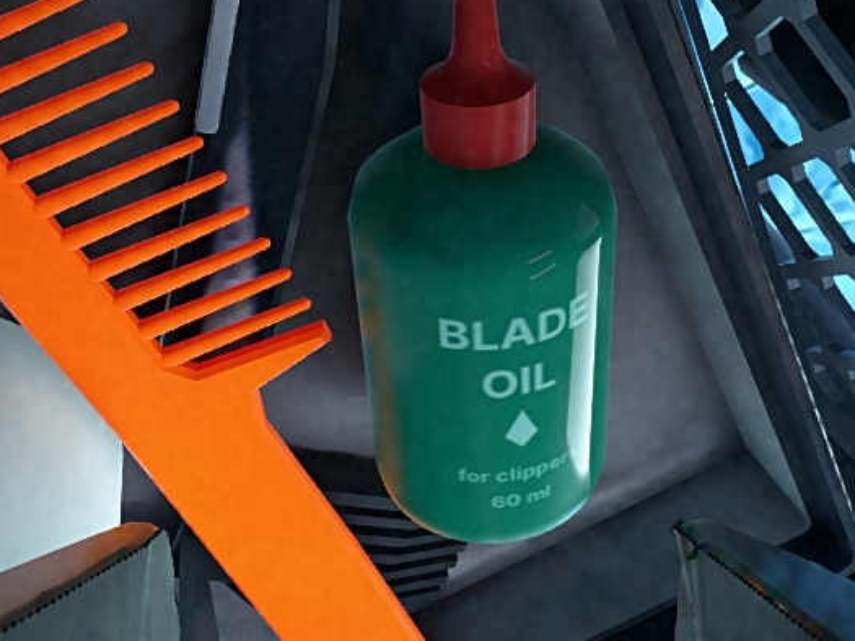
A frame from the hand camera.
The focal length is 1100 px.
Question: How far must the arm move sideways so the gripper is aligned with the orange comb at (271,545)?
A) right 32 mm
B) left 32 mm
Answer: B

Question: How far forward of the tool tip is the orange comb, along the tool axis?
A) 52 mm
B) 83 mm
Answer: B

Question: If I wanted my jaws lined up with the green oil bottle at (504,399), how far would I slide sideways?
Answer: Right 10 mm.

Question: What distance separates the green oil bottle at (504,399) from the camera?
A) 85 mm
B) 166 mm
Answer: B

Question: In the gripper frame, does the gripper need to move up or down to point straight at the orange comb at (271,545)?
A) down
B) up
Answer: A

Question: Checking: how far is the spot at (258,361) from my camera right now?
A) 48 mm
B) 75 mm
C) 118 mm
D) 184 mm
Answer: D

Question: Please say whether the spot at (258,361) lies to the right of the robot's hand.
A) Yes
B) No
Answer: B

